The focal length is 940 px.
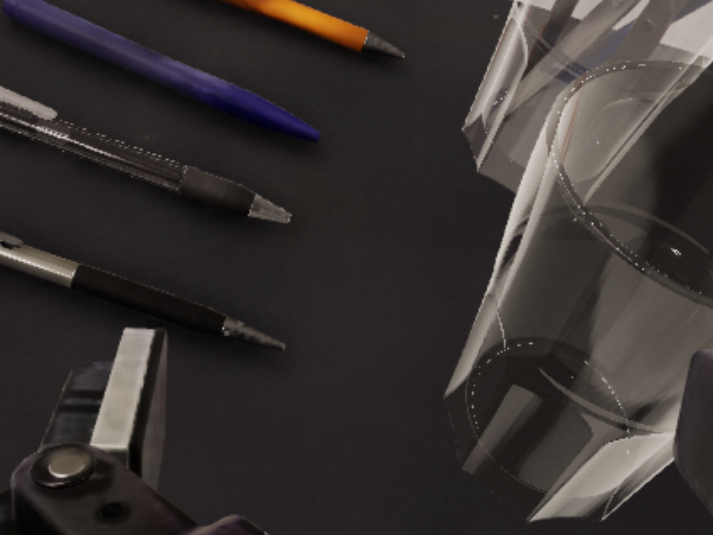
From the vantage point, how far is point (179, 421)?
27.1 centimetres

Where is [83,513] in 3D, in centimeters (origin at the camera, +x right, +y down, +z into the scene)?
(-2.9, 2.5, 9.8)

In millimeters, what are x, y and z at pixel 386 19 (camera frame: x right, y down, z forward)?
(13, -113, 420)

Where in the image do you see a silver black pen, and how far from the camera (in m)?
[196, 321], 0.284 m

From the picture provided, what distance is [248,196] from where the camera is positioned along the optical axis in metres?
0.32

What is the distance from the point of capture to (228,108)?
346 mm

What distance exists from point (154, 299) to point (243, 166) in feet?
0.25

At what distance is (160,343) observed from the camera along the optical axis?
140 mm

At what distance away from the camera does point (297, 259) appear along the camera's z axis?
32.0cm

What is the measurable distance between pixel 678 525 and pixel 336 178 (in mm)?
160

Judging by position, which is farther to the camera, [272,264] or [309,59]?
[309,59]

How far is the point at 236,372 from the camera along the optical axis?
28.7 centimetres

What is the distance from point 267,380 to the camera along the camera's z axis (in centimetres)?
28.8

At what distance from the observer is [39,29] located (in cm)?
34.6

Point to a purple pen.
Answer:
(262,117)

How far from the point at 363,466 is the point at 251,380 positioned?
4.1 cm

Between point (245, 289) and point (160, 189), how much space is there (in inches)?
1.93
